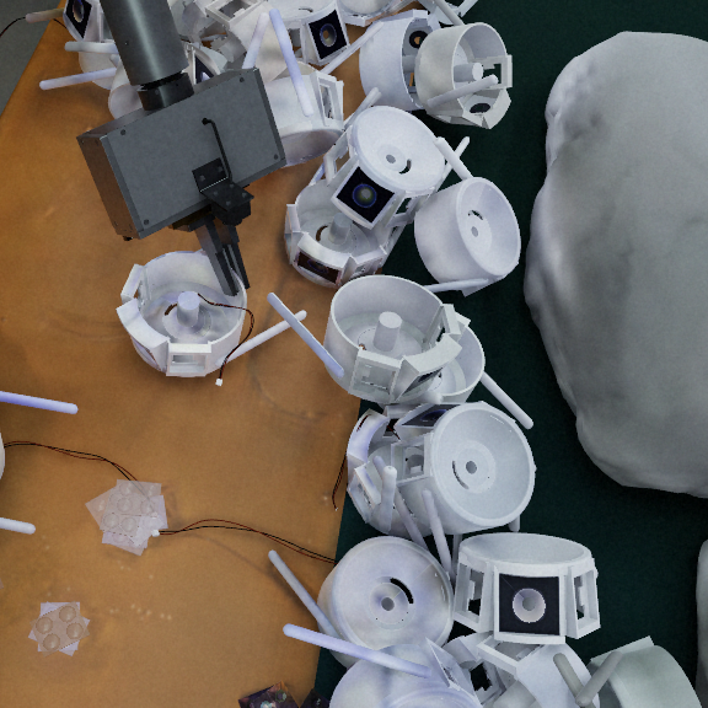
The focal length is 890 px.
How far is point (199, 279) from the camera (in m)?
0.798
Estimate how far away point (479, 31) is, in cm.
95.0
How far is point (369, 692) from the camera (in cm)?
59.3
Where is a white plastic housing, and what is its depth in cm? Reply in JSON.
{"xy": [193, 282], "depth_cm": 80.3}
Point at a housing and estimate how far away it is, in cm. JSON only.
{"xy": [391, 334], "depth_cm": 70.8}
